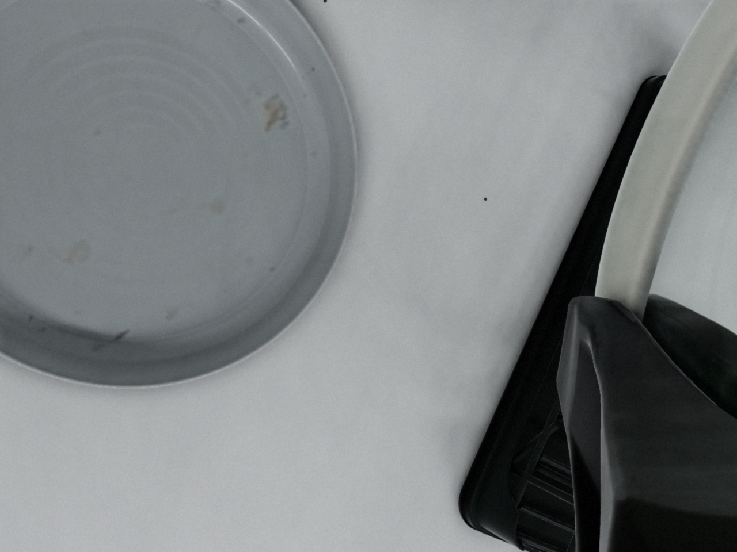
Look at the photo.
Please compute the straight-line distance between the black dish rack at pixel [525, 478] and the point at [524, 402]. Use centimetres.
Around 4.2 cm.

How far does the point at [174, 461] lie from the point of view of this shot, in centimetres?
Around 29.6 cm.

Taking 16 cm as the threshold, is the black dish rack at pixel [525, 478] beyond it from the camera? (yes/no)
Yes.

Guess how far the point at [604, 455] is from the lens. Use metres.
Around 0.071 m.

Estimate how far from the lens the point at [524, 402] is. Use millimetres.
Around 365 mm.

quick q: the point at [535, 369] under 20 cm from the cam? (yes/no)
No.

